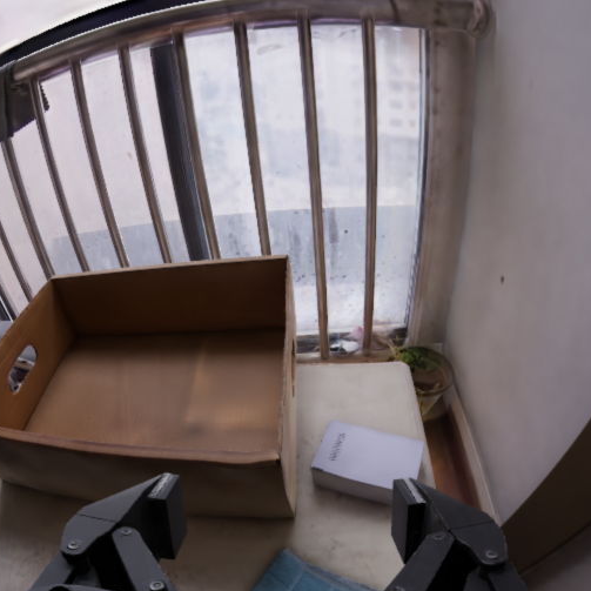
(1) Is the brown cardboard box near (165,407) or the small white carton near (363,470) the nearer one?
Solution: the small white carton
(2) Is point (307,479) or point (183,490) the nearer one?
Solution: point (183,490)
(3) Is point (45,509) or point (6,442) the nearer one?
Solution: point (6,442)
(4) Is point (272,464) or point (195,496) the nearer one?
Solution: point (272,464)
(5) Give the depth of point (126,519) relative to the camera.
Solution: 8 centimetres
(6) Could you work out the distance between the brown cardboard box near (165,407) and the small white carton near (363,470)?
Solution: 23 centimetres
